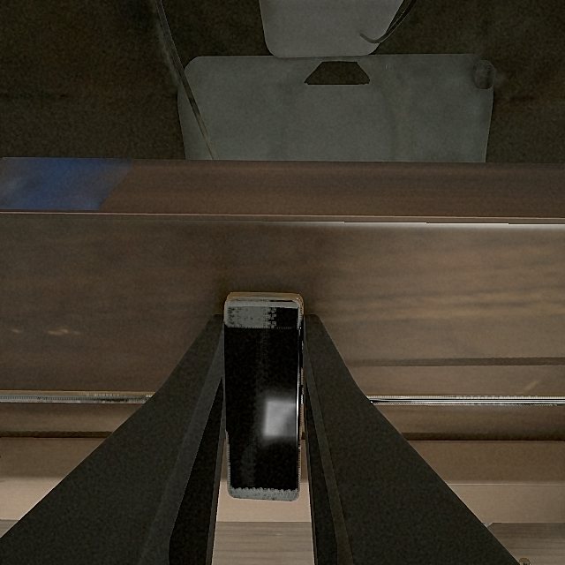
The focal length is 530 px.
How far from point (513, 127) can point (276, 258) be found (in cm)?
104.4

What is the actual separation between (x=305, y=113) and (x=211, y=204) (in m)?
0.911

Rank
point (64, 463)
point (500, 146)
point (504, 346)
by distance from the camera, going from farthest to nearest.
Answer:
1. point (500, 146)
2. point (64, 463)
3. point (504, 346)

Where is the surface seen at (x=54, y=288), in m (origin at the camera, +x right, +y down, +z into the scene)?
(-0.053, 0.001, 0.125)

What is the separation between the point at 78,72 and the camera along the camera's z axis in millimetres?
958

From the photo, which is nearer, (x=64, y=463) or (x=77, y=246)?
(x=77, y=246)

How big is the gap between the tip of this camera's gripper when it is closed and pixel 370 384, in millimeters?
37

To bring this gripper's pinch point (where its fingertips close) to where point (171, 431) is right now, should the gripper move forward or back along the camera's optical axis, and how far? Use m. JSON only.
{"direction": "back", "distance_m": 0.048}

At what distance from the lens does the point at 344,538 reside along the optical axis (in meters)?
0.066

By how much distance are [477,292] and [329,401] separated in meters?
0.054

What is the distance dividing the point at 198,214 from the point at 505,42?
3.218 feet

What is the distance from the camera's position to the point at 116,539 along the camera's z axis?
0.206 ft

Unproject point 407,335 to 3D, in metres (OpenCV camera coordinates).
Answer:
(0.032, 0.013, 0.135)

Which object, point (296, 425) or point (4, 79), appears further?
point (4, 79)

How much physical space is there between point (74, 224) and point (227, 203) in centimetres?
3.2

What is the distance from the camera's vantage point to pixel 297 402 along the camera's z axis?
12.2 centimetres

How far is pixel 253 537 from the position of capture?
21.6cm

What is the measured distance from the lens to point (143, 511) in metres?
0.067

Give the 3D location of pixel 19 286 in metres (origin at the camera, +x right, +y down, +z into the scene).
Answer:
(-0.061, 0.001, 0.125)

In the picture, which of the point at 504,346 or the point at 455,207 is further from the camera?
the point at 504,346

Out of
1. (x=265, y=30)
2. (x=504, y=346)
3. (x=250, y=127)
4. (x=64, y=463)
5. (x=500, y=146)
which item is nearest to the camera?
(x=504, y=346)

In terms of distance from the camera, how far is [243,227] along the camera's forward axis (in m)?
0.113

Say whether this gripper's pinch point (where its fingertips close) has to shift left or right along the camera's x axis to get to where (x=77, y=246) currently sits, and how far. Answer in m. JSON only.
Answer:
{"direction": "left", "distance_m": 0.041}

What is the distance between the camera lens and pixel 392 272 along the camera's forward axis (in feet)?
0.396

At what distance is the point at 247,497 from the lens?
129mm

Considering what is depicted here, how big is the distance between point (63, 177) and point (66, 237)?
0.053 feet

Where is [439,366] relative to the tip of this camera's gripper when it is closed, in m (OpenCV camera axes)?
(0.046, 0.011, 0.012)
